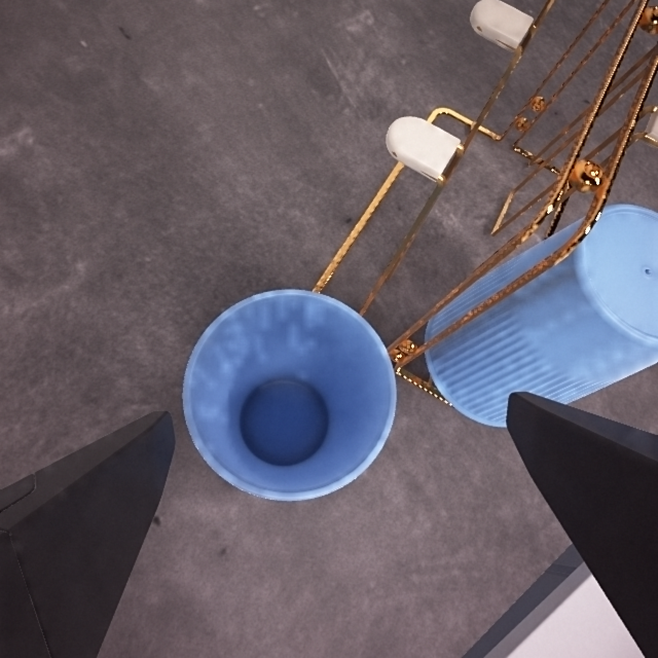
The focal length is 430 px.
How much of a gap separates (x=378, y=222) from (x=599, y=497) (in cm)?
27.0

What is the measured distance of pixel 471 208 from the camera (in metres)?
0.34

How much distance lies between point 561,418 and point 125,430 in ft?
0.31

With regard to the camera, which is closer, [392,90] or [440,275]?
[440,275]

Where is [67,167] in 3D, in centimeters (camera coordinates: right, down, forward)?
(-18.8, -11.7, 30.6)

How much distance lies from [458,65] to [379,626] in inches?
17.67

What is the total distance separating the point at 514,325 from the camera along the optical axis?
6.99 inches

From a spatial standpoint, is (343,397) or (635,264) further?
(343,397)

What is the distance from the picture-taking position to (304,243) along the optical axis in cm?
31.1

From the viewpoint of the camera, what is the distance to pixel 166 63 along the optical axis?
13.78 inches

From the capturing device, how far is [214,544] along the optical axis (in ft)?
0.79

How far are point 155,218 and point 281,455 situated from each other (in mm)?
187

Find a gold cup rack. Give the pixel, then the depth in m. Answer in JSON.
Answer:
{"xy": [512, 24], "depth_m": 0.193}

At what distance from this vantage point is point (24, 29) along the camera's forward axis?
342mm

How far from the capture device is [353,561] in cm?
24.6

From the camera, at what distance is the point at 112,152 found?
315 mm

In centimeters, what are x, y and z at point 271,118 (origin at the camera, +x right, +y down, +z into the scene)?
(-4.6, -17.1, 34.5)

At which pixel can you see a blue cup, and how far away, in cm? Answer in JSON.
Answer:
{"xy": [312, 400], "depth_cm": 27.0}
